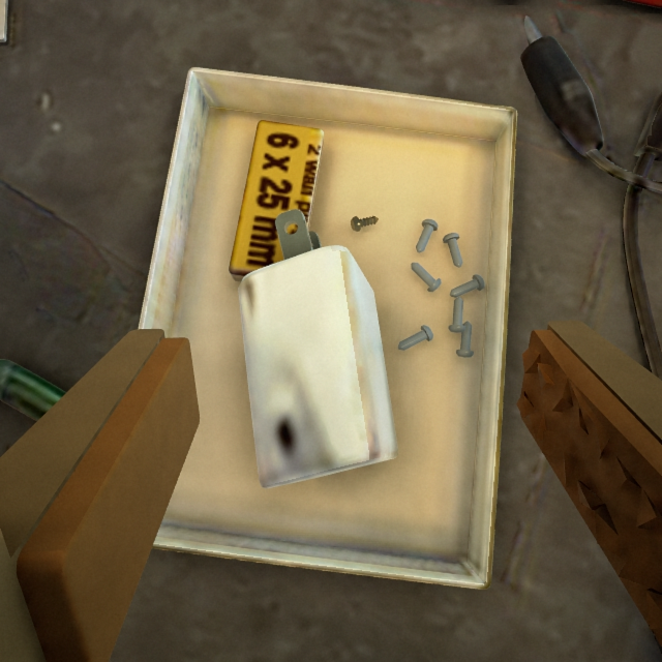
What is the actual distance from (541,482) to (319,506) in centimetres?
5.4

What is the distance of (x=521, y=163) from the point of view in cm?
14.5

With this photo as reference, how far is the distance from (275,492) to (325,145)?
0.090m

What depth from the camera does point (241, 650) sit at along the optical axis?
124mm

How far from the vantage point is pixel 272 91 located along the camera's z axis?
135mm

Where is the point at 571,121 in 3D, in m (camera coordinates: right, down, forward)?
(0.062, -0.054, 0.140)

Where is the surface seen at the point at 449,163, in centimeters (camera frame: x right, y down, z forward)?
(3.2, -4.4, 14.3)

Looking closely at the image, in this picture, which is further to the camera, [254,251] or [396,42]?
[396,42]

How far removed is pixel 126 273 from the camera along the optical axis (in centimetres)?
13.9

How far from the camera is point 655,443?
4.3cm

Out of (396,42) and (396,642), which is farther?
(396,42)

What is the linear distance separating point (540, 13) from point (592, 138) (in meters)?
0.045

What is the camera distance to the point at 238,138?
14.4 centimetres

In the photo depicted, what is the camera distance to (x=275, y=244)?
0.428ft

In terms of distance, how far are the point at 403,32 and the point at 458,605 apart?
5.95 inches

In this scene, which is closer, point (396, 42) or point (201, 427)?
point (201, 427)

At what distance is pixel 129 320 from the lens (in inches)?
5.40
